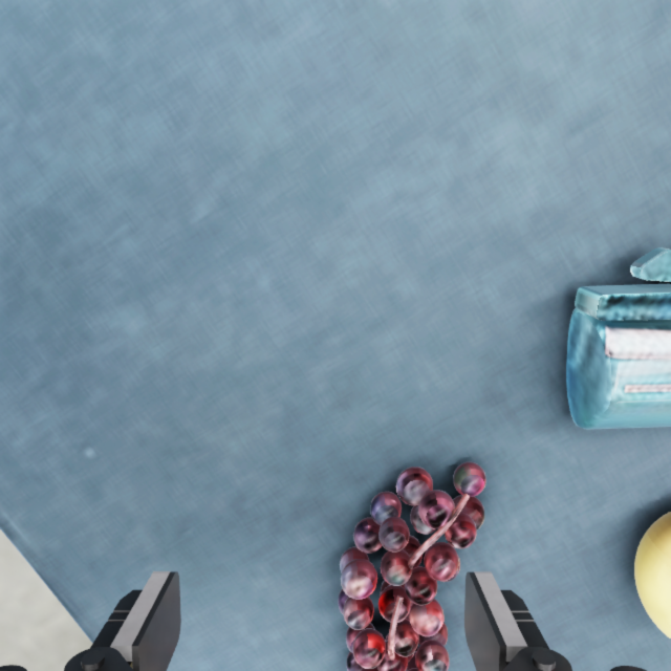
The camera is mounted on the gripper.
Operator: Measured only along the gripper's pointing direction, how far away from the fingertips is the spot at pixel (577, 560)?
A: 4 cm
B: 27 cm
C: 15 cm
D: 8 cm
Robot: C
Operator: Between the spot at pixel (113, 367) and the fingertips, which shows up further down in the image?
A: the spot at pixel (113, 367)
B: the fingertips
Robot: B
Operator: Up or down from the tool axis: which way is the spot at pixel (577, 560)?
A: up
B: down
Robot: B
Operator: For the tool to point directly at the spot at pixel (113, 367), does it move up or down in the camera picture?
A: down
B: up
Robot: B
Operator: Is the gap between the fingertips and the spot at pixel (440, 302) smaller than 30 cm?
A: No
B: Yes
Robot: B
